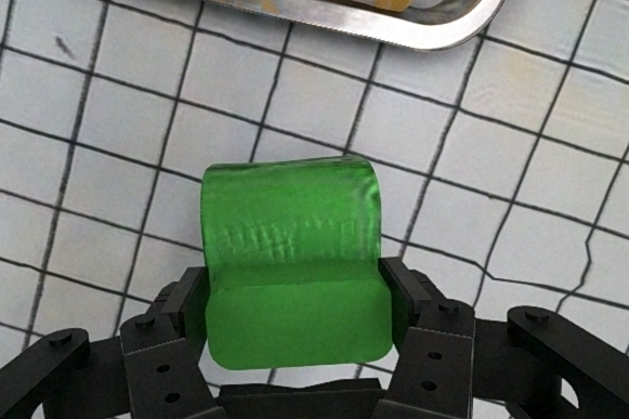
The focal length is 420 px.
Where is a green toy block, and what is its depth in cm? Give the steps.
Pixel: (305, 238)
Opposite edges: (289, 160), (302, 366)
Span in pixels = √((302 − 289)² + (366 − 160)²) = 206 px
True span ≈ 7.2 cm
Depth = focal length × true span ÷ span in pixels = 420 × 7.2 ÷ 206 = 14.7 cm
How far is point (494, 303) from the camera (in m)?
0.235
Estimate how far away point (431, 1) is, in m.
0.211
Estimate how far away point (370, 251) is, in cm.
14.6
